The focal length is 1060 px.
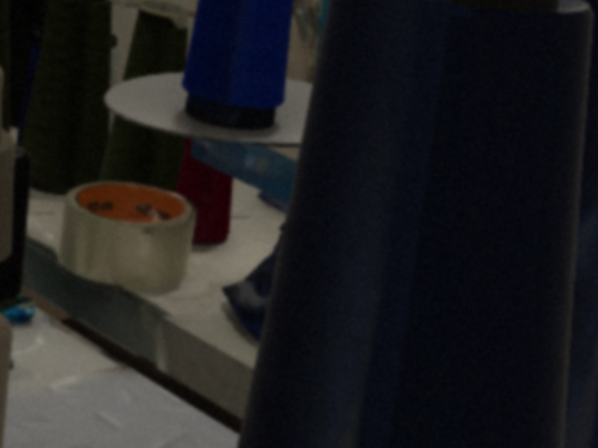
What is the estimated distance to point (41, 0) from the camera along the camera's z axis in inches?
40.12

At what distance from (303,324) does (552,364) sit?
1.92 inches

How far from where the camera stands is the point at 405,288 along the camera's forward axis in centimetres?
18.7

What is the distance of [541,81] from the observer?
0.588 feet

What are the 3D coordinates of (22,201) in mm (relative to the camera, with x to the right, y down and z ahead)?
(-126, -11, 511)

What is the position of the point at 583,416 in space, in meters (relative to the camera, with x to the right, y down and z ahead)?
(0.082, 0.056, 0.300)

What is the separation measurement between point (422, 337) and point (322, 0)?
0.81m

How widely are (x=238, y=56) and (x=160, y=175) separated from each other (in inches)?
14.09

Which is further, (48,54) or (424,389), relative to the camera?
(48,54)

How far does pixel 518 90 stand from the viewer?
178 millimetres

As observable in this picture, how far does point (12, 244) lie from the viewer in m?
0.52

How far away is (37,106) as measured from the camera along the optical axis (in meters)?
0.89

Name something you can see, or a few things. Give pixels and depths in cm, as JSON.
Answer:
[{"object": "clear tape roll", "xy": [104, 246], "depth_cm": 74.7}, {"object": "bright blue thread cone", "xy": [213, 83], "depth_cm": 52.8}, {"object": "navy thread cone", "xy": [430, 62], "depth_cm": 17.7}]

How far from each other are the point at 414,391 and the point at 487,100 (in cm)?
5.4

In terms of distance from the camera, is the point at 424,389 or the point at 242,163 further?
the point at 242,163

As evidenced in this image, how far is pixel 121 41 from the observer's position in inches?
47.20

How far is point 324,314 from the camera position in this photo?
0.644 ft
